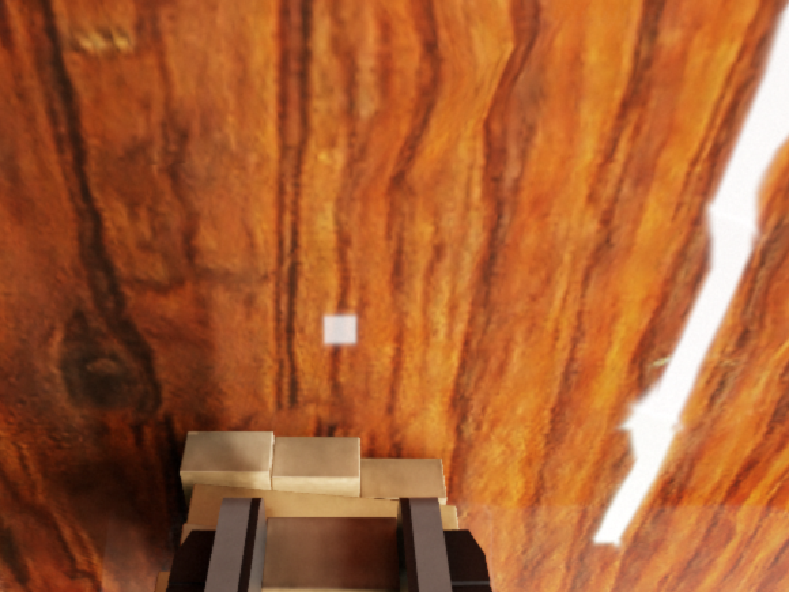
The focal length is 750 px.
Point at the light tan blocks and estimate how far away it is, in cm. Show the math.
Location: (338, 467)
Opposite edges: (272, 466), (360, 466)
Size in the image = 360 − 272 = 88 px
Real size ≈ 2.5 cm
Distance = focal length × real size / size in the image = 750 × 2.5 / 88 = 21.3 cm
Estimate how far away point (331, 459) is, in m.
0.21
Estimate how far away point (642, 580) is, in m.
0.27
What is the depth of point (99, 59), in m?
0.14
